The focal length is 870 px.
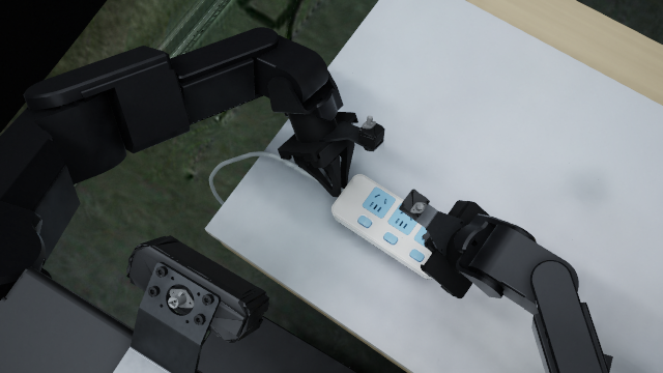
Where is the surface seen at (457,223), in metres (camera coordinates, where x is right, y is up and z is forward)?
(0.148, -0.043, 1.024)

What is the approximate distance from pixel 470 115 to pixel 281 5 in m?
1.043

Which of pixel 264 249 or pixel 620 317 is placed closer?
pixel 620 317

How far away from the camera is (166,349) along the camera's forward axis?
1.917 ft

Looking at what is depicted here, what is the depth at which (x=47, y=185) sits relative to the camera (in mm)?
811

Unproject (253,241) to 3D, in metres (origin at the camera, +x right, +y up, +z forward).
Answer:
(-0.108, -0.076, 1.203)

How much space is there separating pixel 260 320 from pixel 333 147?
0.568 meters

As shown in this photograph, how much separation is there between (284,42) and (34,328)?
59.8cm

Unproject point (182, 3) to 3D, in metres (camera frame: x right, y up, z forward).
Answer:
(-0.374, 0.460, 2.195)

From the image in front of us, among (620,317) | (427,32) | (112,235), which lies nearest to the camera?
(620,317)

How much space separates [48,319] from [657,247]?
82.0cm

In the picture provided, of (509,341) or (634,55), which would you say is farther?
(634,55)

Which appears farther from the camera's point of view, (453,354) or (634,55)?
(634,55)

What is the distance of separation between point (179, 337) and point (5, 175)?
32.7cm

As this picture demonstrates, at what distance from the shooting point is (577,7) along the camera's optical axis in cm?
129.7

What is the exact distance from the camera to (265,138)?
2.045m

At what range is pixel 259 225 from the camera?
1.211 m

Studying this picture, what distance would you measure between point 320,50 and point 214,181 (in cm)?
41.1

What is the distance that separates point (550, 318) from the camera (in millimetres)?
891

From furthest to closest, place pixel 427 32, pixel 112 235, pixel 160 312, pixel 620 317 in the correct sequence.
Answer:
pixel 112 235 → pixel 427 32 → pixel 620 317 → pixel 160 312

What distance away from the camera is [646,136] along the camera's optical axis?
47.14 inches

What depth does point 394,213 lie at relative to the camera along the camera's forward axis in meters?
1.167

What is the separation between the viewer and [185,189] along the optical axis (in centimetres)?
202.2
